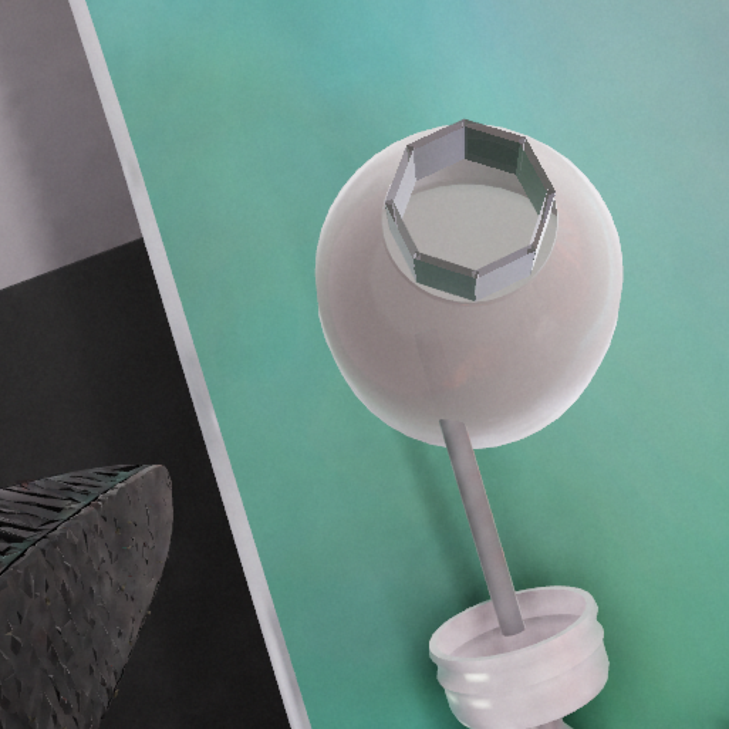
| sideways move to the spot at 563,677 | 0.018 m to the right |
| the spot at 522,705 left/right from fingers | 0.010 m to the right |
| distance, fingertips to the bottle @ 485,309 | 0.051 m |
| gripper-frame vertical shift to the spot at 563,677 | 0.061 m down |
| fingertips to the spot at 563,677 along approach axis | 0.048 m |
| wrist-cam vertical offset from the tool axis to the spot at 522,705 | 0.066 m down |
